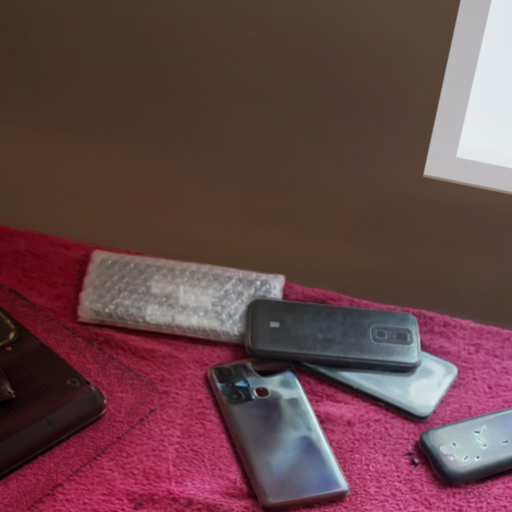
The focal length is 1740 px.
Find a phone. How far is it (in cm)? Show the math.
Pixel: (339, 331)
Opposite edges: (245, 326), (419, 342)
Span in pixels = sqrt((419 - 245)^2 + (342 - 326)^2) = 175 px
Actual span ≈ 15.5 cm
Depth = focal length * actual span / span in pixels = 1740 * 15.5 / 175 = 154.1 cm
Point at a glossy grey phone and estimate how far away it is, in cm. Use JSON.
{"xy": [277, 466], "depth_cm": 141.4}
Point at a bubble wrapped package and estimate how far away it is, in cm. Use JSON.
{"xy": [116, 278], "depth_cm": 154.2}
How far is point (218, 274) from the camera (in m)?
1.568
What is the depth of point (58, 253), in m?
1.573
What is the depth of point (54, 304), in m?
1.525
